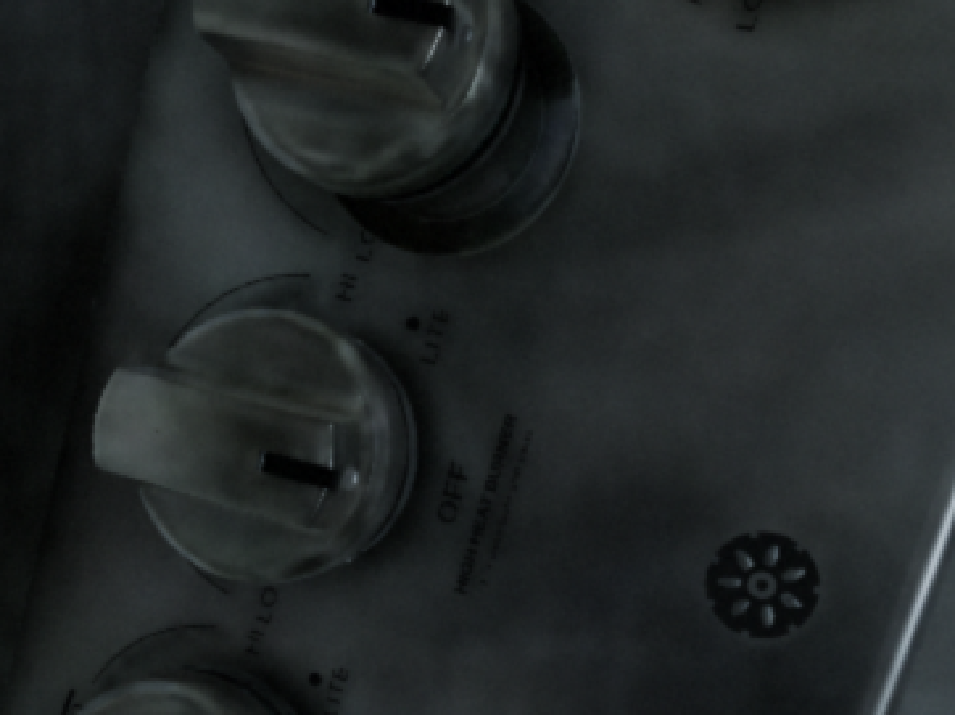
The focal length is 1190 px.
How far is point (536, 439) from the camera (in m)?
0.190
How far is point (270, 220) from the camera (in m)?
0.201
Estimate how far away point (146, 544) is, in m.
0.213
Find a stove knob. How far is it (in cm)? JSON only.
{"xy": [220, 436], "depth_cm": 16.4}
